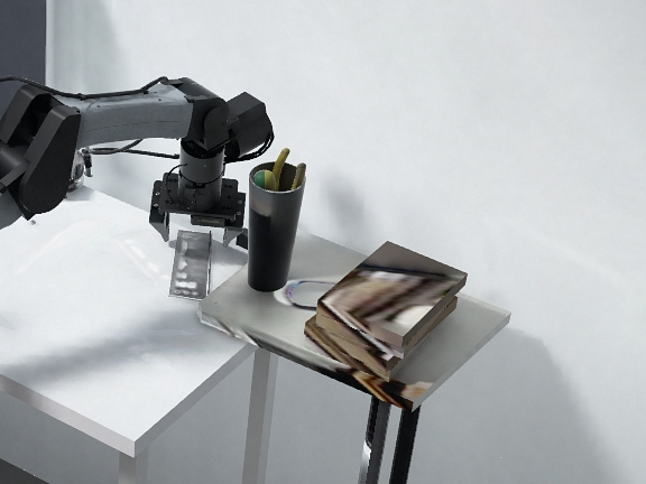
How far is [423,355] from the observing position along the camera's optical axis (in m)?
1.811

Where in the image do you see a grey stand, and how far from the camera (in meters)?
(241, 309), 1.860 meters

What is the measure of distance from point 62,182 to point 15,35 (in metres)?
0.481

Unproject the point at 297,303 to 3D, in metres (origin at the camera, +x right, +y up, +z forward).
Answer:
(-0.033, -0.080, 1.885)

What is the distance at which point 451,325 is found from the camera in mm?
1875

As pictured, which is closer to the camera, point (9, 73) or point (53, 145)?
point (53, 145)

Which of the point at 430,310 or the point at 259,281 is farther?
the point at 259,281

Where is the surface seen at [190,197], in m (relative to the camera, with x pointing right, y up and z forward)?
(-0.175, 0.058, 1.897)

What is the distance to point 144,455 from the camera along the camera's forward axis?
5.761 feet

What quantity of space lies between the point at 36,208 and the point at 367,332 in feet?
1.374

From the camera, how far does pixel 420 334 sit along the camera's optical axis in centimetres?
177.2

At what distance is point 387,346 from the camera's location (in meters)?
1.740

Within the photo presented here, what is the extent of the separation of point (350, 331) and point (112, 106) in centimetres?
39.3

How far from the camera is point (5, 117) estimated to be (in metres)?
1.669

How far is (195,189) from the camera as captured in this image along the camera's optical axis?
1.882 meters

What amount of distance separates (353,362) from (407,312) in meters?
0.092

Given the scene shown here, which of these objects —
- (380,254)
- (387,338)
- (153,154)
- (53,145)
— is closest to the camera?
(53,145)

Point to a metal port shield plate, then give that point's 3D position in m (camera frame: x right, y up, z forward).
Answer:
(192, 258), at (-0.180, -0.022, 1.980)

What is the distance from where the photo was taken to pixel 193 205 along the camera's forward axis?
1.879 meters

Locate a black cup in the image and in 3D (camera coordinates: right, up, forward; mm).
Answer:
[267,231], at (-71, 14, 1839)
